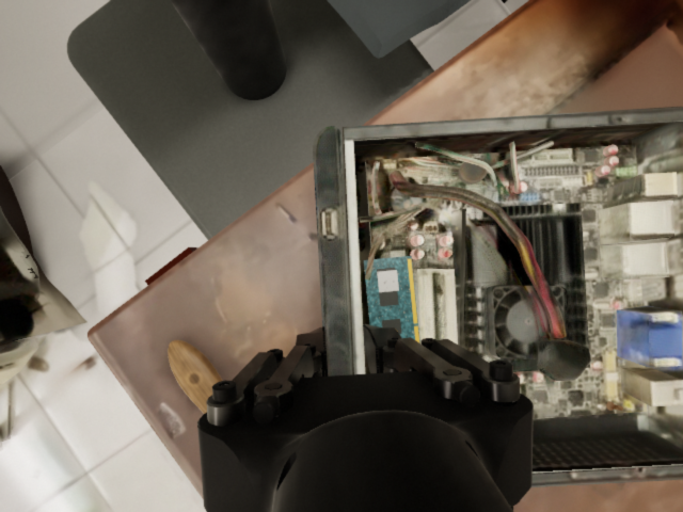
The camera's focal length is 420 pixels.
[INFO] farther from viewpoint the spot at pixel [231, 208] vs the spot at pixel [544, 420]: The spot at pixel [231, 208]
[INFO] viewer distance to the wooden handled brush seen at [193, 363]: 26.8cm
[INFO] the spot at pixel [168, 43] depth estimate: 82.4cm
[INFO] camera range to the spot at pixel [267, 405]: 10.9cm
[INFO] the spot at pixel [487, 453] farther than the spot at pixel [343, 459] by: 2.5cm
[INFO] the spot at pixel [434, 201] depth estimate: 26.6cm
[INFO] direct distance the spot at pixel [267, 405]–the wooden handled brush seen at [193, 363]: 17.8cm
[INFO] the spot at pixel [487, 453] / the spot at pixel [434, 201] distance: 18.7cm
